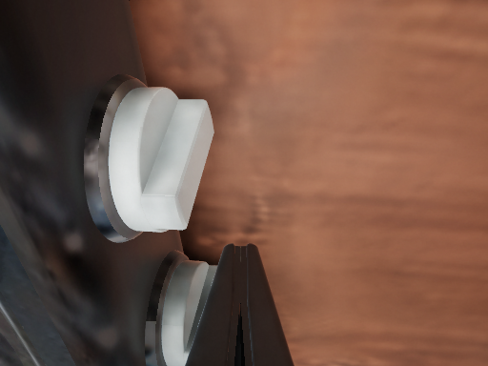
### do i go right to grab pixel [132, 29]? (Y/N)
N

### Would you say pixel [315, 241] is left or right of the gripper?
right

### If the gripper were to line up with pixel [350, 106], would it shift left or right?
right

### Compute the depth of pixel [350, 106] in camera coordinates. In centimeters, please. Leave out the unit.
9.4

